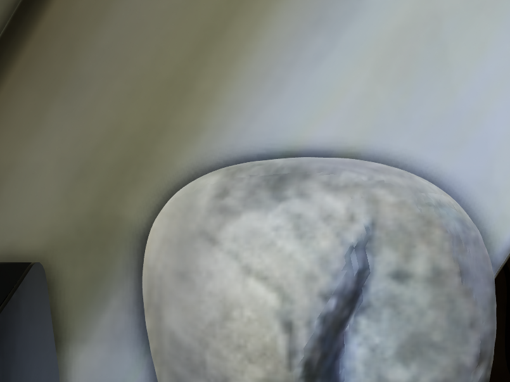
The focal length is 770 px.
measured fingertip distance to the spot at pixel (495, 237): 0.03m
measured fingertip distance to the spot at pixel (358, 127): 0.03m
